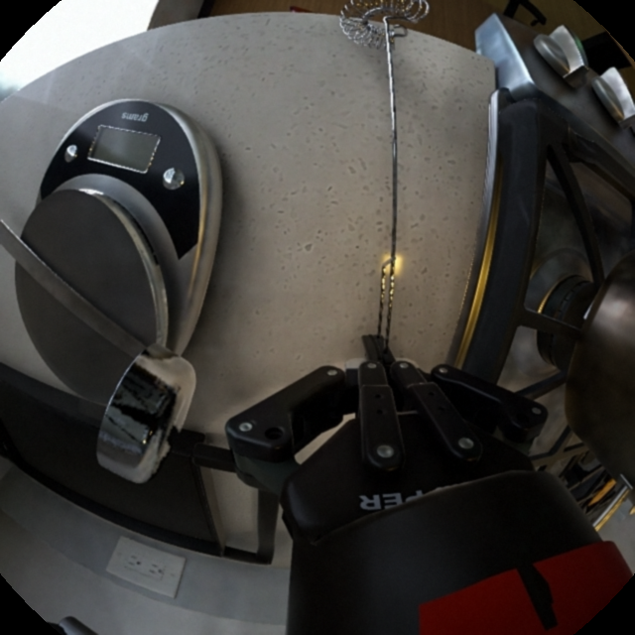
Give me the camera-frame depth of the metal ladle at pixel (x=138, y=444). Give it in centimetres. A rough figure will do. Around 8 cm.
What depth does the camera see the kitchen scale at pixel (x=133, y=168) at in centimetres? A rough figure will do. About 12 cm from the camera.
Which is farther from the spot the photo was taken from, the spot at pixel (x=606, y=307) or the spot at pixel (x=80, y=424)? The spot at pixel (x=80, y=424) is the farther one.
